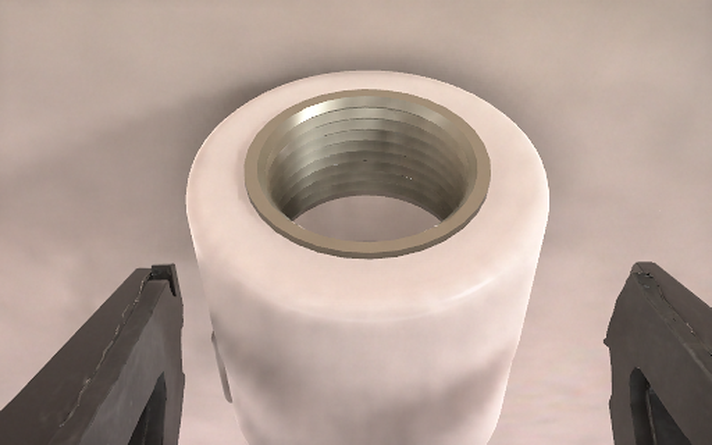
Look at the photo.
Is the point at x=257, y=188 at less than 20 centimetres from the camera? Answer: yep
Is the white pipe fitting at x=399, y=262 at less than 3 centimetres from the camera? Answer: nope
Is the point at x=611, y=31 at less than 4.7 centimetres from the camera? Answer: nope
